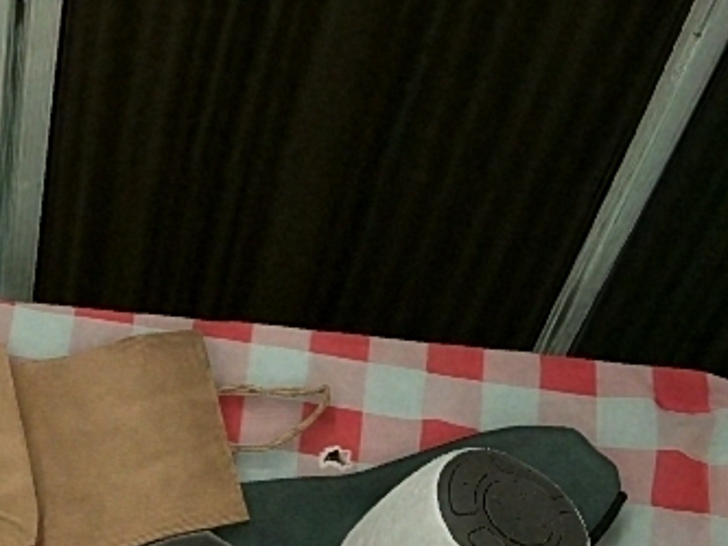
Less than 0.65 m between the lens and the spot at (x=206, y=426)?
No.
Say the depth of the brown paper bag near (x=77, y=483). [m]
The photo places the brown paper bag near (x=77, y=483) at a depth of 1.3 m.
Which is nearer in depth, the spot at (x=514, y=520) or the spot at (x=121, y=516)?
Looking at the spot at (x=514, y=520) and the spot at (x=121, y=516), the camera sits closer to the spot at (x=514, y=520).
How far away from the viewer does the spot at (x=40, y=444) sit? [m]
The camera is separated from the spot at (x=40, y=444) by 1.3 m.
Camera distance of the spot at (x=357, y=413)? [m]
From the viewpoint of this photo, the spot at (x=357, y=413) is 1.4 m away.
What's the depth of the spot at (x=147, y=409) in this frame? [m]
The range from the camera to the spot at (x=147, y=409) is 1.4 m.
